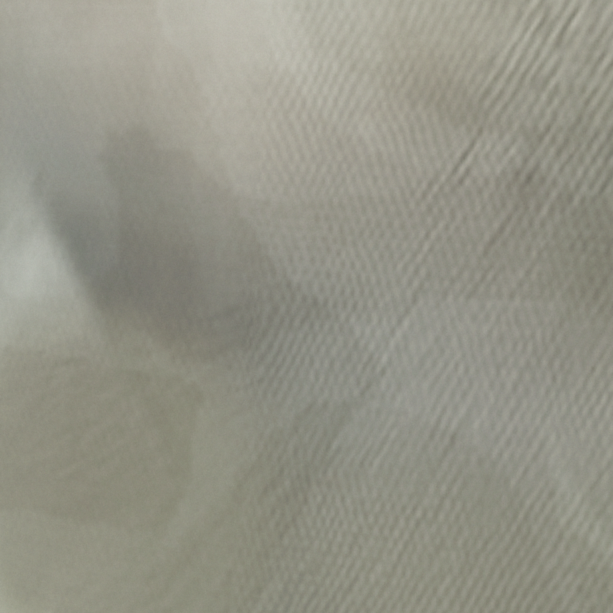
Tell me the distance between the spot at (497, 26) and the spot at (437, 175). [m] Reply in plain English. I get 0.040 m.
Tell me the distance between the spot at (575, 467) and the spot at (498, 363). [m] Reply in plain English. I get 0.036 m.
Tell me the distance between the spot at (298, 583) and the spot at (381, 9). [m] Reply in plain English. I get 0.168 m.
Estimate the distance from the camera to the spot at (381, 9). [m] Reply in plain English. Maybe 0.183 m.
